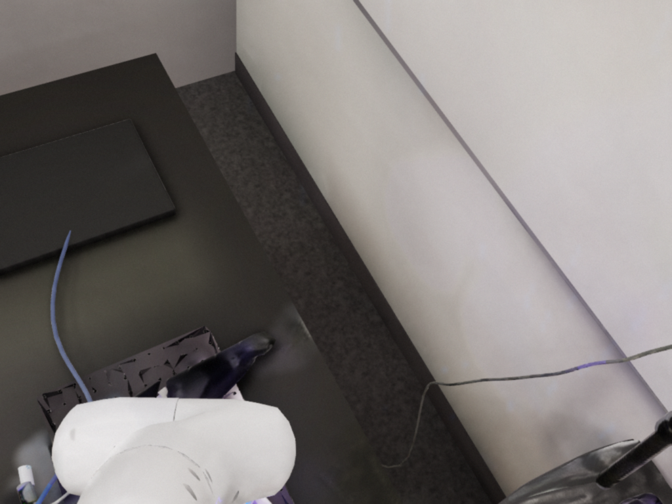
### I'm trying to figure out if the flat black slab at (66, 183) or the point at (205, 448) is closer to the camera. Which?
the point at (205, 448)

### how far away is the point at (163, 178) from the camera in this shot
1.52 meters

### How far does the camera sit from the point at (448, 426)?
2.05 meters

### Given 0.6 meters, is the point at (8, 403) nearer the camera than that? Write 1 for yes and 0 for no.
0

